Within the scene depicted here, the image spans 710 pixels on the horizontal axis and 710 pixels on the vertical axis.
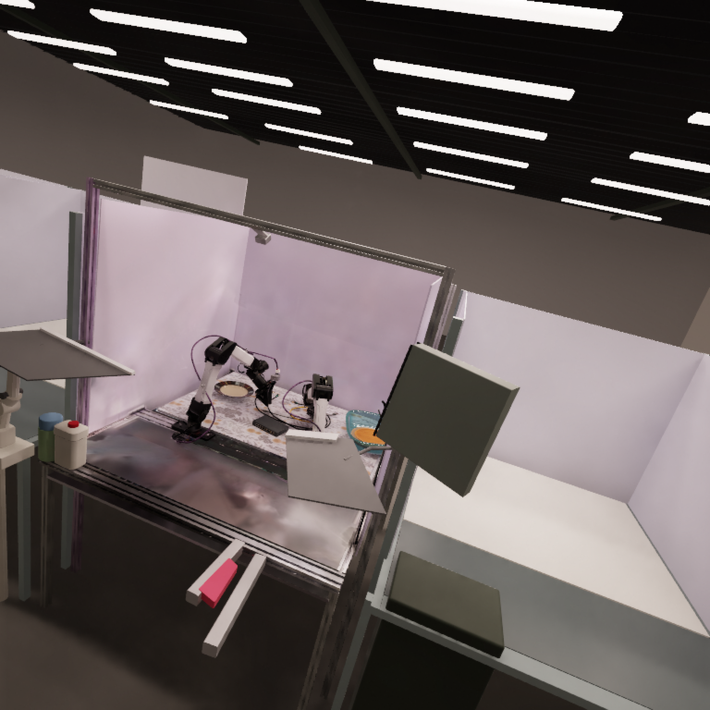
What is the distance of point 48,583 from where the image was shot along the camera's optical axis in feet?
5.642

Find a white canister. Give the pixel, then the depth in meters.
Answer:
(76,438), 1.444 meters

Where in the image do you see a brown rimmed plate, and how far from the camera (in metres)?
(233,388), 2.410 metres

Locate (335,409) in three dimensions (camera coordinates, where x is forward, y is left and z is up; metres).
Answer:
(2.483, 0.122, -0.332)

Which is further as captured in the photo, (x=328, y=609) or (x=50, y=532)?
(x=50, y=532)

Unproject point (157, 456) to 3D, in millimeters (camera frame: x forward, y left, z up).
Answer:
(1671, 815, -418)

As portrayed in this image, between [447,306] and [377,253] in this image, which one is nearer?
[377,253]

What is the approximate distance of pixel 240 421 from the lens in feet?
6.843

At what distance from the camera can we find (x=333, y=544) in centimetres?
143.0

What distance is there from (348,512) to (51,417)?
1.164 meters

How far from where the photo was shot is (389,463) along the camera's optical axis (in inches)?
52.84

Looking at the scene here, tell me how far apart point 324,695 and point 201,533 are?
0.917 m

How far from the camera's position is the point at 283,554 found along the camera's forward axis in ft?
4.403

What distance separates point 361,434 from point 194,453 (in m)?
0.823

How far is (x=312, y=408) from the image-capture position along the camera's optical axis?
2.148 metres

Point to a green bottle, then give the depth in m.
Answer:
[43, 447], 1.477 m

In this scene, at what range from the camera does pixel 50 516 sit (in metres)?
1.623

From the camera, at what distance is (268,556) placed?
132.1 centimetres

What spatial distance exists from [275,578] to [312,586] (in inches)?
4.82

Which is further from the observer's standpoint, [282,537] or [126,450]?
[126,450]
